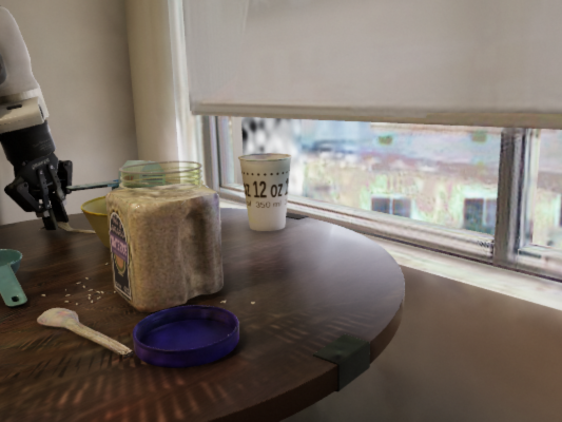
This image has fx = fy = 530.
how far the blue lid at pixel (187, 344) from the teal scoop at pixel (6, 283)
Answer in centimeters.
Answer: 27.0
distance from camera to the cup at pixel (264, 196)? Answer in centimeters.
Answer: 87.1
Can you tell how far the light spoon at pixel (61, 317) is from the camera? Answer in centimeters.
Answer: 54.7
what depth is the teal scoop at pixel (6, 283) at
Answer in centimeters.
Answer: 62.6
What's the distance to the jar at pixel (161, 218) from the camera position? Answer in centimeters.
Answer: 55.6
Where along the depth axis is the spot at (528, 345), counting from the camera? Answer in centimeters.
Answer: 107.4
